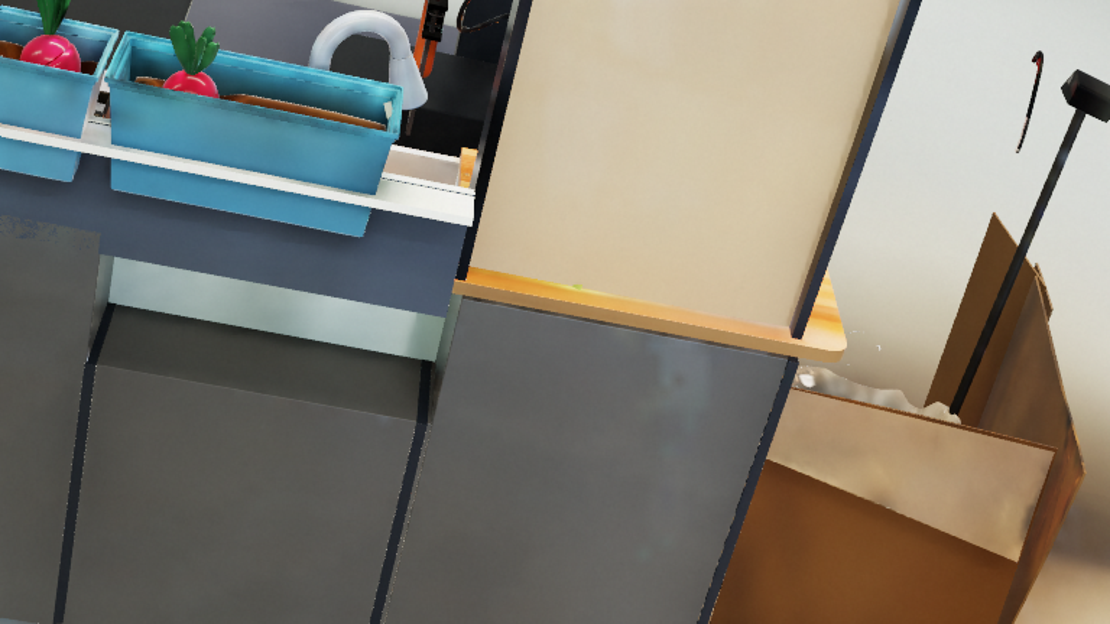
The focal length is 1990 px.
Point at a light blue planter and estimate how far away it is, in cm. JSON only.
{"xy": [349, 136], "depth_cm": 177.3}
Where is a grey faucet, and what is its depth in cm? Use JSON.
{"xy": [357, 22], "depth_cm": 184.5}
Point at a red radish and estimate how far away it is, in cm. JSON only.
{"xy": [192, 59], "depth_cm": 175.9}
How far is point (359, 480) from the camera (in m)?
2.023
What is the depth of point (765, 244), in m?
1.922
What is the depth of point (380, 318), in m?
2.055
